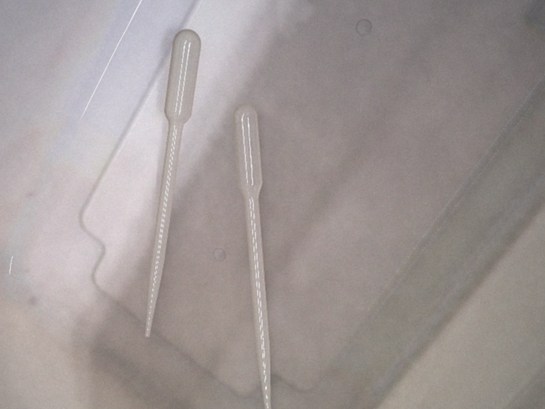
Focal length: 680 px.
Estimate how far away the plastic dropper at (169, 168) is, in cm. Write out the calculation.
Actual size ≈ 13.8 cm
Edge pixels: (145, 336), (189, 29)
Size in the image = sqrt((189 - 145)^2 + (336 - 29)^2) = 310 px
Distance from the camera = focal length * actual size / size in the image = 680 * 13.8 / 310 = 30.3 cm
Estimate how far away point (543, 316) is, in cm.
18.5
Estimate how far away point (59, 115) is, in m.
0.31
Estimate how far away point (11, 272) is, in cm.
34.3
